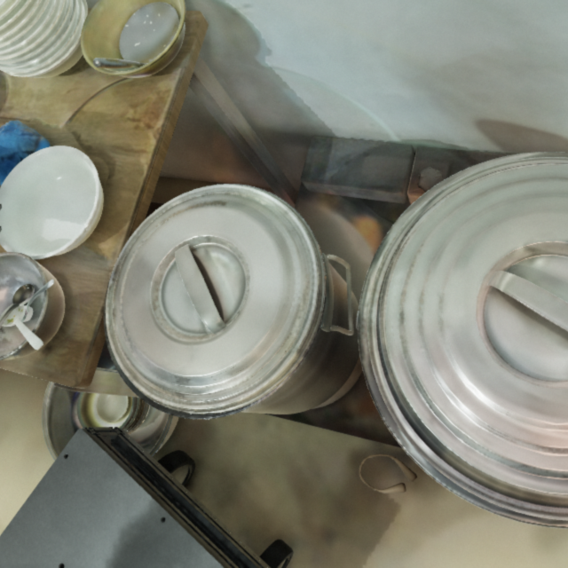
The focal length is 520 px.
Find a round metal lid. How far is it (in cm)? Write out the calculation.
Position in the image: (235, 327)
Edges: (131, 382), (299, 214)
Apparent span = √((299 - 131)² + (382 - 214)²) = 238 px
True span ≈ 30.1 cm
Distance = focal length · true span / apparent span = 520 · 30.1 / 238 = 65.8 cm
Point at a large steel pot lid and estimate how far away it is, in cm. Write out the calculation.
Position in the image: (504, 284)
Edges: (565, 157), (565, 519)
Apparent span = 519 - 157 = 362 px
True span ≈ 36.4 cm
Distance = focal length · true span / apparent span = 520 · 36.4 / 362 = 52.3 cm
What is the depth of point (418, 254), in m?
0.561
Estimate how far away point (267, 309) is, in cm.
61.8
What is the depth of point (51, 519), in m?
1.023
